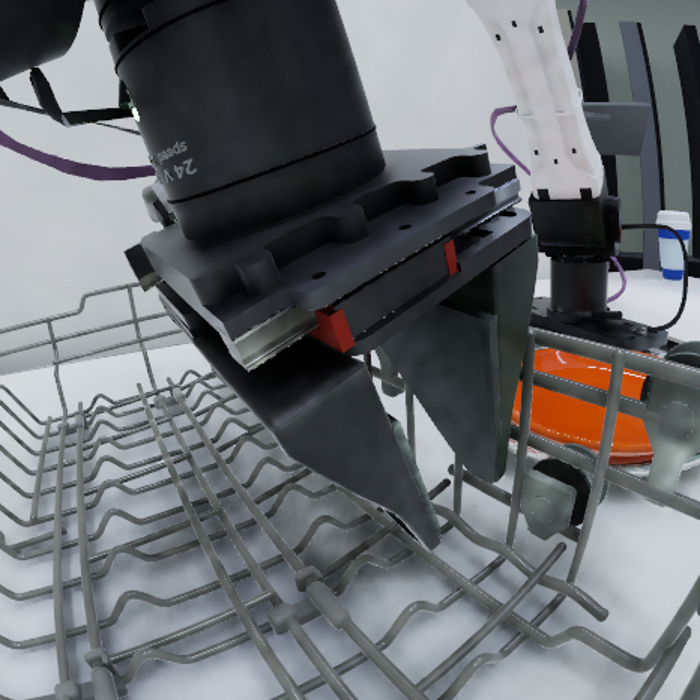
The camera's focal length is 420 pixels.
Can you tell if the dish rack at [687, 389] is more than 40 millimeters away from the camera? Return JSON.
Answer: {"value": true}
So how far away from us is point [619, 284] in this picture (mm)? Return JSON.
Answer: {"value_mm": 627}
If I'm looking through this camera, how far away is point [317, 368] (mm)? Return JSON.
Answer: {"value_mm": 78}
distance the dish rack at [687, 389] and point [619, 284]
Give it in mm. Return JSON.
Answer: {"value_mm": 683}
Looking at this photo, is point [253, 654] farther from the camera than point [400, 242]? Return JSON.
Answer: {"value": true}
